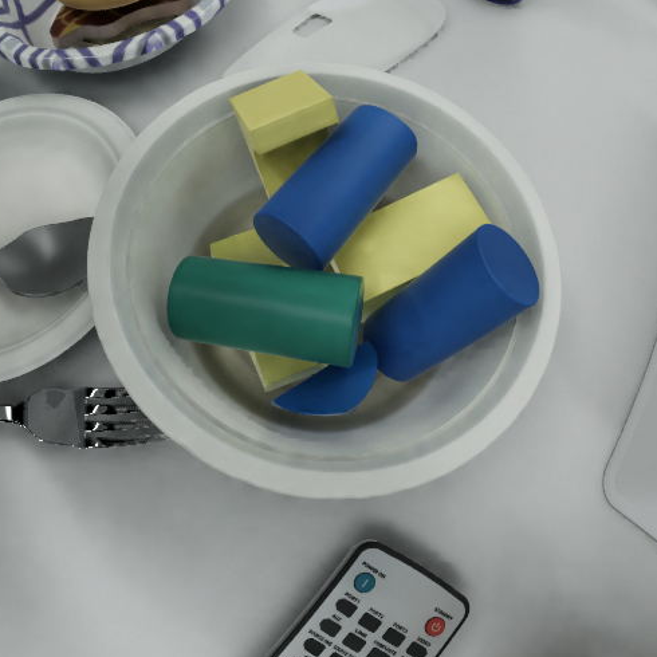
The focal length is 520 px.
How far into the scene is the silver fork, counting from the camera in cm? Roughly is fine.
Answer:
19
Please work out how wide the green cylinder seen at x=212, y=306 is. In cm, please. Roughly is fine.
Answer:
3
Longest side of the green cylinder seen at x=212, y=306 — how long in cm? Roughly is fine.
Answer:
6
